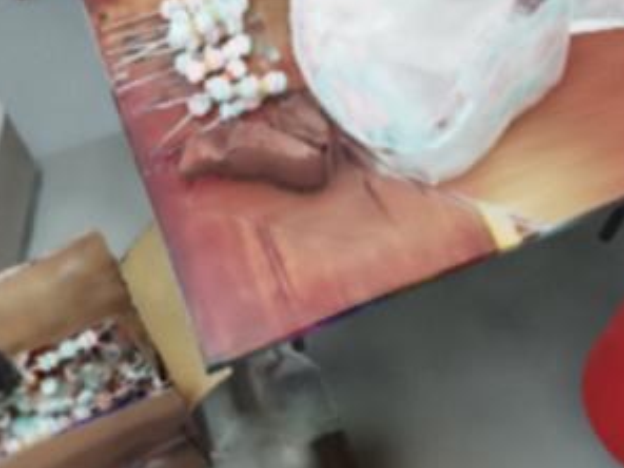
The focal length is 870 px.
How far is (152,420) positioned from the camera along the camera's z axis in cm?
123.8

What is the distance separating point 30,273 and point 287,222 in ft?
1.519

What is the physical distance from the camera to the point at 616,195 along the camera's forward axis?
1.084 m

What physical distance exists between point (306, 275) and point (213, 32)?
361mm

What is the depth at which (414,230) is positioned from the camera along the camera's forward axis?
42.01 inches

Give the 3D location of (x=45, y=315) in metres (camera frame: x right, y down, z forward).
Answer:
(-0.453, 0.138, 1.438)

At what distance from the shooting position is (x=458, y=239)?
106.1cm

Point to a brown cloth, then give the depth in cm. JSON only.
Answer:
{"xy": [277, 148], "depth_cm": 104.2}

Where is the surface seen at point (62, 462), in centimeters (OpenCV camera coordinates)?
(-35.9, 32.9, 121.0)

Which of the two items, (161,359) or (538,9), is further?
(161,359)

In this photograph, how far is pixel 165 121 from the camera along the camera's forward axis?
114.8 cm

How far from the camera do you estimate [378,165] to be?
3.641ft

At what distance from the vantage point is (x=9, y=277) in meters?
1.236

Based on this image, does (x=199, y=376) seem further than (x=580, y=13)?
Yes

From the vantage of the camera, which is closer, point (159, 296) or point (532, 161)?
point (532, 161)

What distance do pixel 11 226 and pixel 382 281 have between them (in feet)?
2.951

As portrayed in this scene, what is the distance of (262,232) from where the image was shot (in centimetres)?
107.0

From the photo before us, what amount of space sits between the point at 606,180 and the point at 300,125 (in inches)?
14.98
